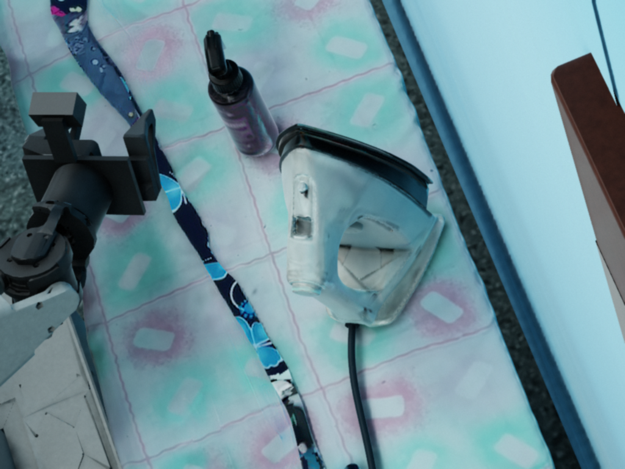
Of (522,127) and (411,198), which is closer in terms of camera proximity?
(522,127)

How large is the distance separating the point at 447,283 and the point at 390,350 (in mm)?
81

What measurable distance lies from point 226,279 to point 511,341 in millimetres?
917

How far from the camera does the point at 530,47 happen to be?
0.836m

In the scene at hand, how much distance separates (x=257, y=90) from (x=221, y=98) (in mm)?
39

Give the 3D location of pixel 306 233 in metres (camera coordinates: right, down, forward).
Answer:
(-0.005, -0.001, 1.917)

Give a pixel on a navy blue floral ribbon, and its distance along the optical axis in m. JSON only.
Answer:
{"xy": [260, 344], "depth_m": 2.104}

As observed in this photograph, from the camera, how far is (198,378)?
2.107 metres

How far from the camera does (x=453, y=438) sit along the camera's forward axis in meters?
2.016

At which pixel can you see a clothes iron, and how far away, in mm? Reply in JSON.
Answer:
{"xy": [383, 247], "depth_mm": 2076}

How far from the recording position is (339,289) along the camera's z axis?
77.50 inches

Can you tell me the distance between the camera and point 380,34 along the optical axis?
88.22 inches

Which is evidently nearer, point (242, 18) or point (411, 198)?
point (411, 198)

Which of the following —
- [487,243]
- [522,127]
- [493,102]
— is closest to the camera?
[522,127]

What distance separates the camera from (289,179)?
192.1 cm

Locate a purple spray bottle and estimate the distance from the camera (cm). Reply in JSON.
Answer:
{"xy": [251, 112], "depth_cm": 214.2}

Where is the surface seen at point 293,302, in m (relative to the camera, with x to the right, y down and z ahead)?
(-0.018, 0.063, 2.121)

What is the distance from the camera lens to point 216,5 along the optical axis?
2.305 m

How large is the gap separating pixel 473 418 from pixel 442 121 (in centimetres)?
70.6

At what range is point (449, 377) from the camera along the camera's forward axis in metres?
2.045

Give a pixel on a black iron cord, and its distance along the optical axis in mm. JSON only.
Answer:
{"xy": [361, 418], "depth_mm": 2031}
